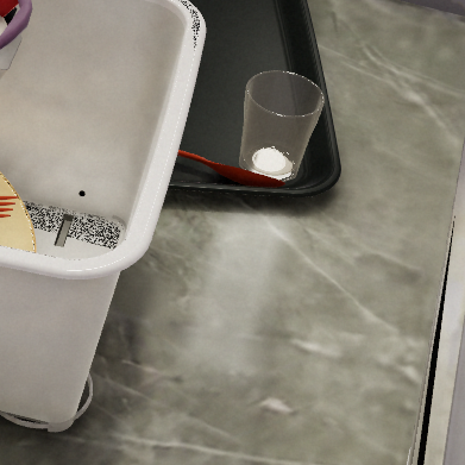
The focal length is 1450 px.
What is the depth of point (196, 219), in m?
1.018
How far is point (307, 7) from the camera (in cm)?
121.1
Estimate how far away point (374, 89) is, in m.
1.160
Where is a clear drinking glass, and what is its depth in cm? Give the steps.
Pixel: (270, 99)
Edge pixels: (244, 113), (311, 134)
Apparent size = √((311 − 244)² + (134 − 113)²) = 70 px
Physical size ≈ 5.0 cm
Depth = focal length × physical size ÷ apparent size = 1450 × 5.0 ÷ 70 = 103.6 cm
